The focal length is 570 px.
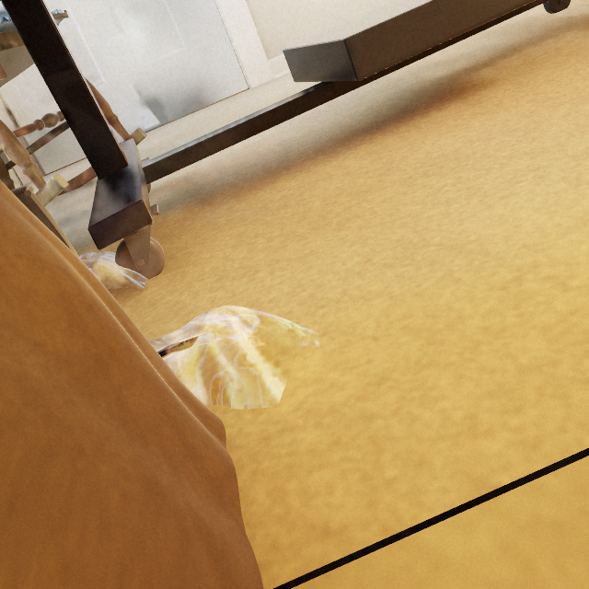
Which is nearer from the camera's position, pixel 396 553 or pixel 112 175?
pixel 396 553

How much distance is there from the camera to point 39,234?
0.36m

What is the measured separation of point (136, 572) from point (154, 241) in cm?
57.0

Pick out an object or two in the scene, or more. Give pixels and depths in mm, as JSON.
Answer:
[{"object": "wooden chair", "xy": [16, 157], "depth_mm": 1239}]

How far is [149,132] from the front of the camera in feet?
7.63

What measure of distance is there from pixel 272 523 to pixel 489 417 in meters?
0.14

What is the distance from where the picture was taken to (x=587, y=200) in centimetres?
50.6

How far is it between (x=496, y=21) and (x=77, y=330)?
977 mm

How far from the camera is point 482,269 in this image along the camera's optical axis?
47.0cm

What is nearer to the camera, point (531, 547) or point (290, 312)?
point (531, 547)

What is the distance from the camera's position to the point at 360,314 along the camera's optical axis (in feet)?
1.57

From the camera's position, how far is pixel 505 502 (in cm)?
28.3

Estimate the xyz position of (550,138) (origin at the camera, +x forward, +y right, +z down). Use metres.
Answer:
(0.665, 0.298, -0.182)

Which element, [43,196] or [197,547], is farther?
[43,196]

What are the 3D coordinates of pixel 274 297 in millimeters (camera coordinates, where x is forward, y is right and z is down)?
(566, -20, 3)

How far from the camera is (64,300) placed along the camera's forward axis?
0.32 metres

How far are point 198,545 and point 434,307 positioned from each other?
266mm

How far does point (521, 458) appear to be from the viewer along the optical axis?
0.969ft
